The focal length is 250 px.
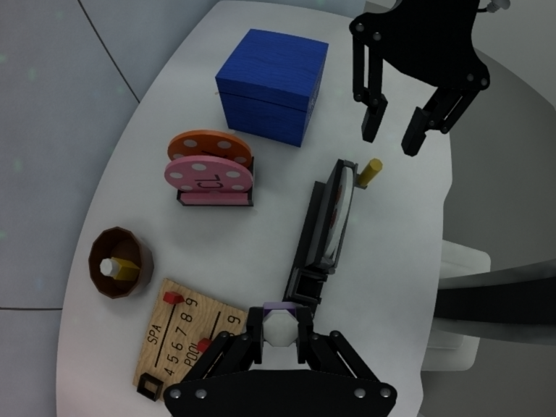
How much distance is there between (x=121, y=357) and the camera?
0.866 ft

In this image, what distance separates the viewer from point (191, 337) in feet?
0.889

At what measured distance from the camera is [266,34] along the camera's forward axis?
29.1cm

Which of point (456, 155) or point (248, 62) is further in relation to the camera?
point (456, 155)

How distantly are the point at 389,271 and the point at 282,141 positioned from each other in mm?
239

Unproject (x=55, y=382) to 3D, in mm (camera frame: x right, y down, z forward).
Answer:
(-396, 309, 234)

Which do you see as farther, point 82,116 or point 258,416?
point 82,116

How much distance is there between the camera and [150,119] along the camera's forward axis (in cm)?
37.8

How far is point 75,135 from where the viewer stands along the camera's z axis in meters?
0.267

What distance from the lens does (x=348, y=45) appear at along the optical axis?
1.456 feet

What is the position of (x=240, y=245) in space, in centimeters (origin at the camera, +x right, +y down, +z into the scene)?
(-4.8, 4.8, 31.8)

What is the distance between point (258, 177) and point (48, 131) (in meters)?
0.306

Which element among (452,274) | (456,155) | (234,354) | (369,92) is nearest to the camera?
(234,354)

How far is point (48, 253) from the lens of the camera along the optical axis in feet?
0.826

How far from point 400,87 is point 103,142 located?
0.553 m

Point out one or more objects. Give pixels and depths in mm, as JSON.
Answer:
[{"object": "purple vial", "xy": [280, 317], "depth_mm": 120}, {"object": "pink disc", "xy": [215, 180], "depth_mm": 278}, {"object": "white disc", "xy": [332, 233], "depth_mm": 222}, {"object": "box", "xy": [254, 103], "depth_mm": 293}, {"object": "black rack", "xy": [309, 246], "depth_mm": 312}, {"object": "yellow vial", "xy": [113, 270], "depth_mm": 238}]

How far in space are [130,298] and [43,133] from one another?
255 mm

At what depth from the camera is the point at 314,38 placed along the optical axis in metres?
0.447
